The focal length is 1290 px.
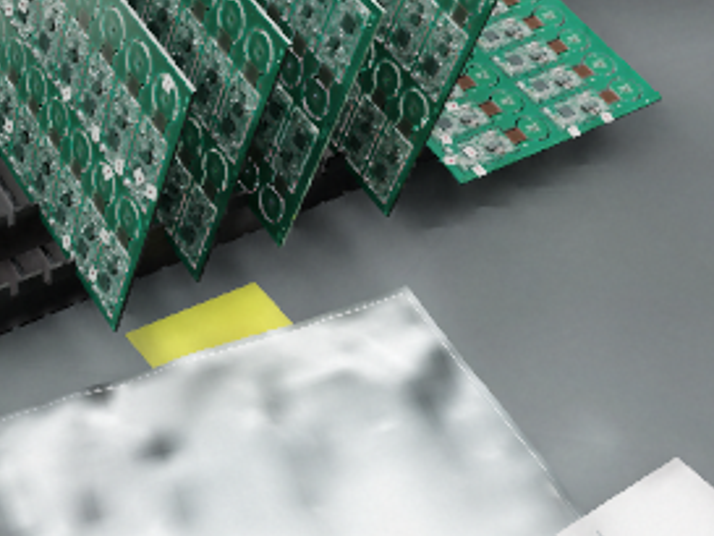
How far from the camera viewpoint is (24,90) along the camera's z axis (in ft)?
1.863

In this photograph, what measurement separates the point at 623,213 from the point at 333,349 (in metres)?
0.184

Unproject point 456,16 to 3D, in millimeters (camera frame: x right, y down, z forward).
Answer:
(42, -108, 555)

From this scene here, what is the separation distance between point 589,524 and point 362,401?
11.1 centimetres

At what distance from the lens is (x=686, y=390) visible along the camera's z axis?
609mm

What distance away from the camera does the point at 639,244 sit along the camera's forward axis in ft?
2.174

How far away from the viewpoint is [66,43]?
529mm

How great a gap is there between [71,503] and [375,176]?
0.690 feet

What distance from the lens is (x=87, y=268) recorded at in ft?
1.822

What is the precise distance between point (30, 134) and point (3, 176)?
6.0cm

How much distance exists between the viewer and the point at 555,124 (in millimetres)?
658

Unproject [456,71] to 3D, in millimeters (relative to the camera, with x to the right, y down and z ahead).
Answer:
(43, -85, 560)

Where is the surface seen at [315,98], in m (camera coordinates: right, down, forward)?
(-0.018, -0.073, 0.552)

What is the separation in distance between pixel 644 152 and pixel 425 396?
214 millimetres

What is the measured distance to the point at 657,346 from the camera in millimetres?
623

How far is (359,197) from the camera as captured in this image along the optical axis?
0.653 meters

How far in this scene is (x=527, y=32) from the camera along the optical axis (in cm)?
69.9

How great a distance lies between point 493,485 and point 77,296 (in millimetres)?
204
